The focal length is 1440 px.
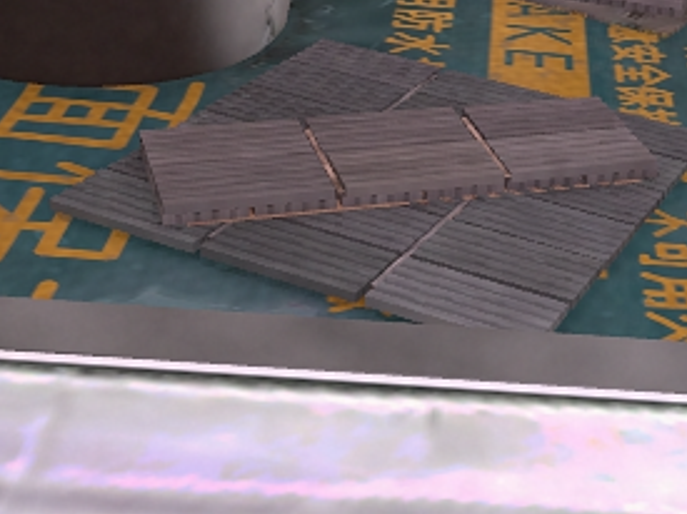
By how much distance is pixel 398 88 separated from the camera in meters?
0.971

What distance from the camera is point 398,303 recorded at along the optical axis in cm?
73.2

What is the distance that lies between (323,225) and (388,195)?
46 mm

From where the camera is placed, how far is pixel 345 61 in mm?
1012

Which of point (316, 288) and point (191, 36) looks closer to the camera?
point (316, 288)

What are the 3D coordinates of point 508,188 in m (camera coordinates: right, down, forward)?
(0.097, -0.041, 0.841)

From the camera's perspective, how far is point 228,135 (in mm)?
869

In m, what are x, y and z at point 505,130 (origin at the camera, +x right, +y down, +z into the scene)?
(0.100, -0.078, 0.884)

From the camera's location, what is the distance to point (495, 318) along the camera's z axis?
72.0cm

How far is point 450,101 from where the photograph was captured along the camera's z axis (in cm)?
95.8

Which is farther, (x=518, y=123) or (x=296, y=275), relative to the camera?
(x=518, y=123)

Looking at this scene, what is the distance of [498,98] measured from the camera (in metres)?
0.962

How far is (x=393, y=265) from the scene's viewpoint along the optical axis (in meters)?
0.767

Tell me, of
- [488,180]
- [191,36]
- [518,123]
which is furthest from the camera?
[191,36]

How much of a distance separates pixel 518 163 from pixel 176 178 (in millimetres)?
196

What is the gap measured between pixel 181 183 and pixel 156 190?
16mm

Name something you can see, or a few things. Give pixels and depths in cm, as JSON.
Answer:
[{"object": "grey ribbed tile sheet", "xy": [385, 260], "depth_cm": 77.1}]

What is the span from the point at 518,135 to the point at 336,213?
0.138m
